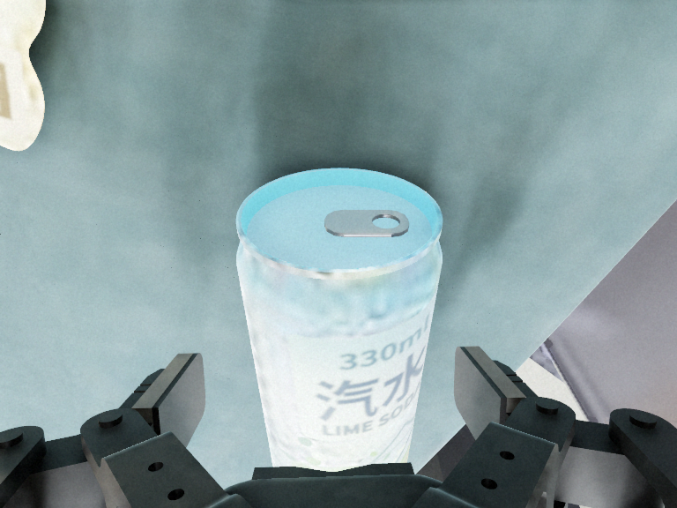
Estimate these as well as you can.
Estimate the distance from the camera to point [419, 197]. I need it in cm.
11.7
Estimate the distance from the camera to point [162, 468]. I need it in cm.
7.3
Estimate the distance from the camera to point [353, 284]. I need it in cm.
9.0
Estimate the distance from the camera to point [227, 89]. I need it in cm.
11.6
Estimate the distance from the camera to point [21, 116]. I need it in cm.
10.3
Estimate the distance from the camera to point [90, 339]. I need it in cm.
16.9
Estimate the distance that separates point [90, 339] and point [162, 468]. I need it in cm.
11.9
What's the camera depth reading for point [448, 254], in cm?
15.2
